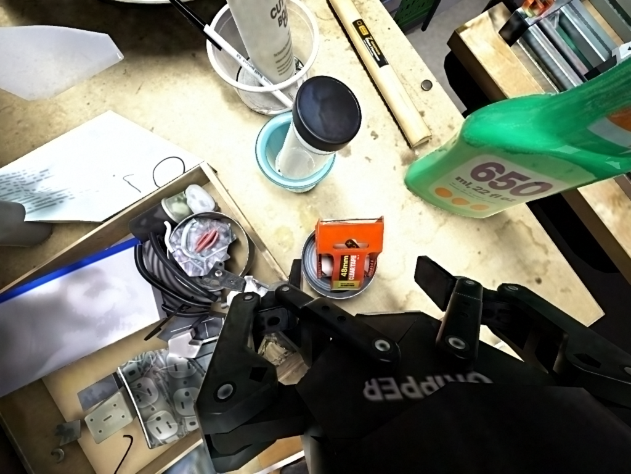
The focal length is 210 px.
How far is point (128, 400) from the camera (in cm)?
21.6
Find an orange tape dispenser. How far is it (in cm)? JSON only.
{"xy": [361, 239], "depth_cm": 18.5}
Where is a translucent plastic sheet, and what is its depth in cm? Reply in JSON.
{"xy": [81, 52], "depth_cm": 27.5}
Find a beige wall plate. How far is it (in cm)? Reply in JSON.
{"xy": [108, 418], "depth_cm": 20.9}
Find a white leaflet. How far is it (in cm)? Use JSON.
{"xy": [118, 150], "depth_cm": 25.4}
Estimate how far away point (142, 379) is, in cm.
21.7
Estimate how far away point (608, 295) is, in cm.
120.1
